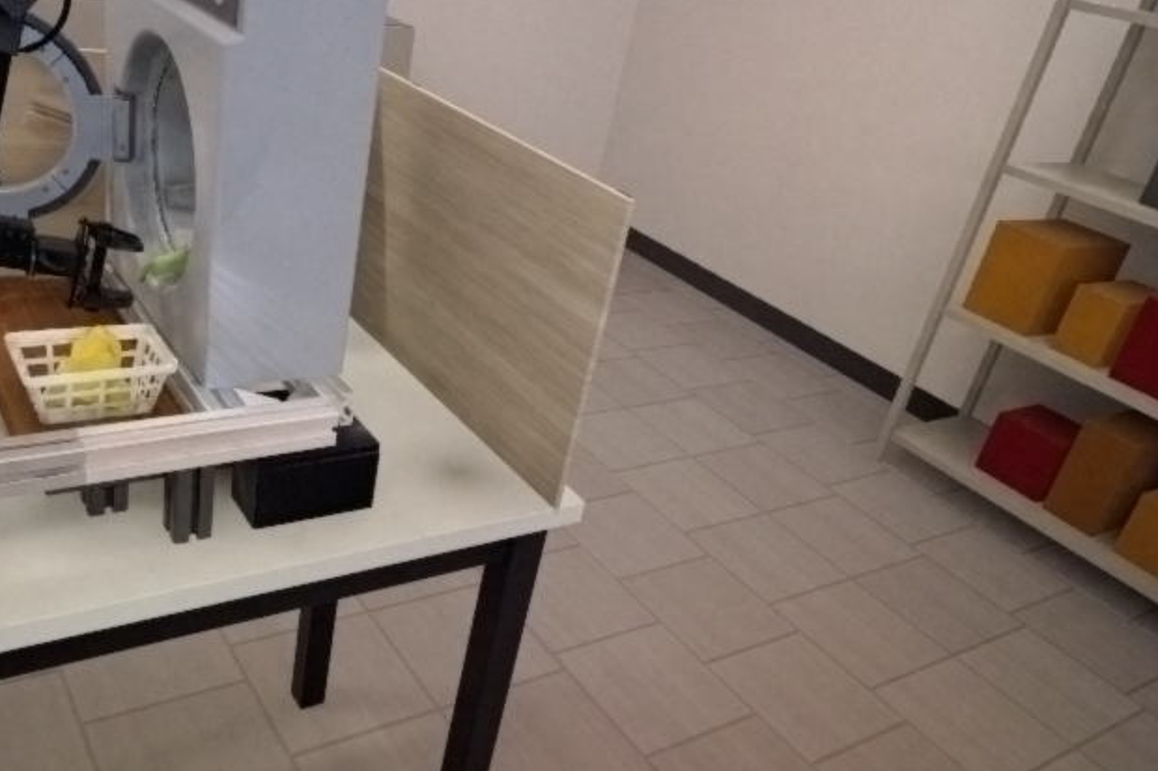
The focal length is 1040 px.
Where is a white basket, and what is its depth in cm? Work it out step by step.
Position in the image: (55, 417)
Endpoints: (20, 379), (177, 366)
Apparent size = sqrt((177 - 20)^2 + (379 - 366)^2) = 158 px
True size: about 14.5 cm
Depth = focal length * true size / apparent size = 1040 * 14.5 / 158 = 95.4 cm
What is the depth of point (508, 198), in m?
1.204
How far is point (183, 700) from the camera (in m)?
1.889
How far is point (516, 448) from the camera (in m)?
1.256
